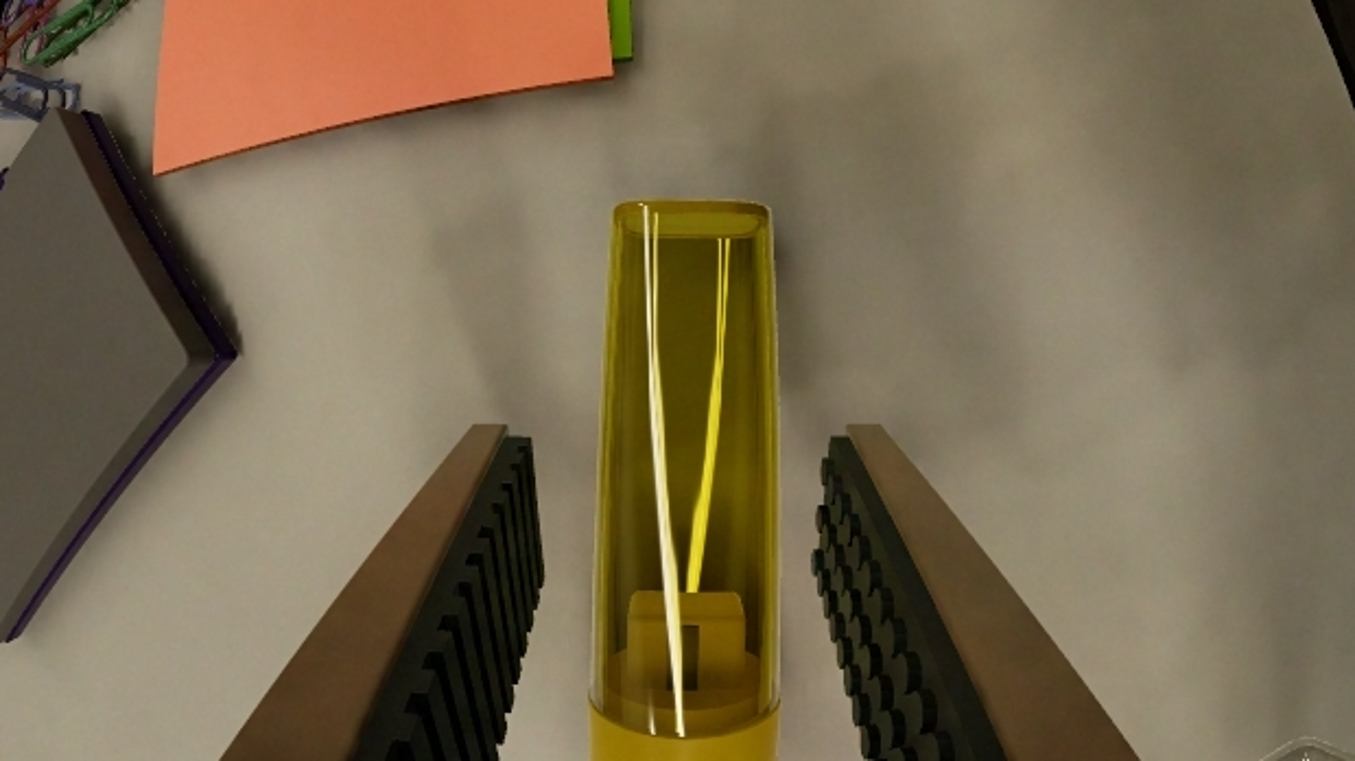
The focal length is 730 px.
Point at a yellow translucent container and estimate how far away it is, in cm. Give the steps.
Location: (711, 403)
Opposite edges: (685, 199), (685, 736)
Size in the image = 736 - 199 = 537 px
True size ≈ 6.3 cm
Distance = focal length * true size / size in the image = 730 * 6.3 / 537 = 8.6 cm
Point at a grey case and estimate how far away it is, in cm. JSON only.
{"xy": [9, 499], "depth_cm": 9.2}
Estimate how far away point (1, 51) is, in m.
0.09
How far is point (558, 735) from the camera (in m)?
0.11
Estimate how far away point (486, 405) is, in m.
0.10
